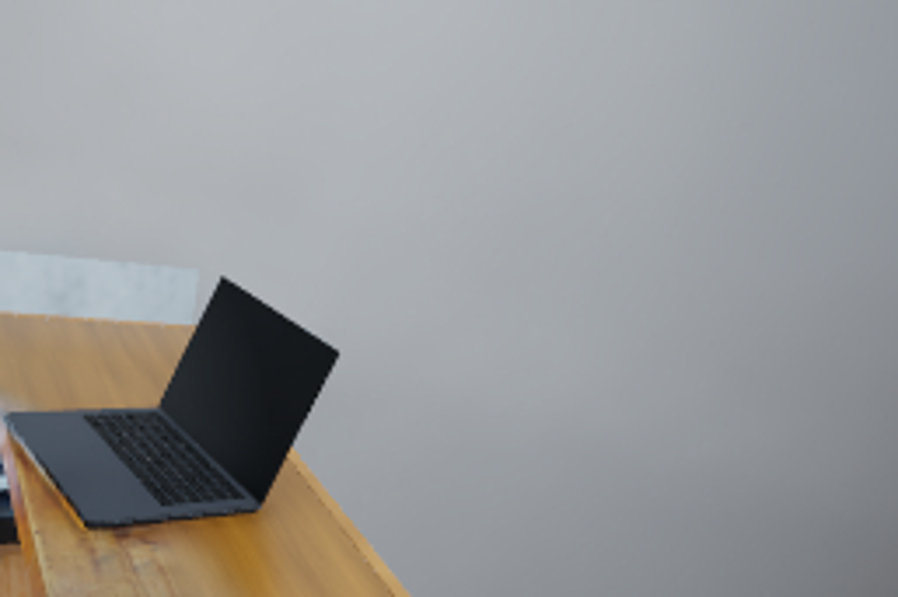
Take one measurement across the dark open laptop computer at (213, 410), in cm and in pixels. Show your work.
True size ≈ 34.9 cm
Endpoints: (70, 502), (321, 342)
Size in pixels = √((321 − 70)² + (502 − 342)²) = 298 px
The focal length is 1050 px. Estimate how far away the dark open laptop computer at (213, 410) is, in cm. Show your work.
Distance = focal length × true size ÷ size in pixels = 1050 × 34.9 ÷ 298 = 123.0 cm
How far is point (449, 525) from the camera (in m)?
2.55
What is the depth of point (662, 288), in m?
2.53
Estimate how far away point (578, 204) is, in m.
2.34
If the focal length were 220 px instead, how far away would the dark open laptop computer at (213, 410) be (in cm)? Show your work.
Distance = focal length × true size ÷ size in pixels = 220 × 34.9 ÷ 298 = 25.8 cm
